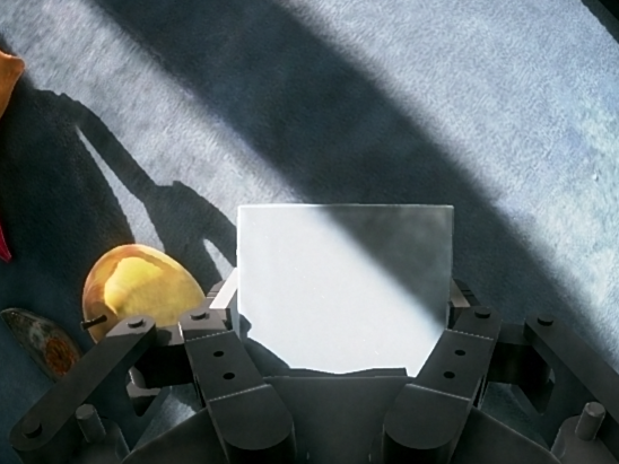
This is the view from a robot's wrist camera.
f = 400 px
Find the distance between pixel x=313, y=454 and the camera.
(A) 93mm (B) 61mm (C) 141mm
(B) 61mm
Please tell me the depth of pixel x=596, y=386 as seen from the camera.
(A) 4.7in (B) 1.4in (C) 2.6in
(C) 2.6in
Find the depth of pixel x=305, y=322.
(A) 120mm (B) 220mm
(A) 120mm
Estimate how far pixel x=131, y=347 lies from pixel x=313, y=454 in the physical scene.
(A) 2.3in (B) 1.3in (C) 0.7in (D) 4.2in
(A) 2.3in
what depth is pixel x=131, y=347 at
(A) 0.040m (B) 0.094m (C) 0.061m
(B) 0.094m
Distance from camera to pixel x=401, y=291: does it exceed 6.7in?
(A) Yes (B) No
(B) No
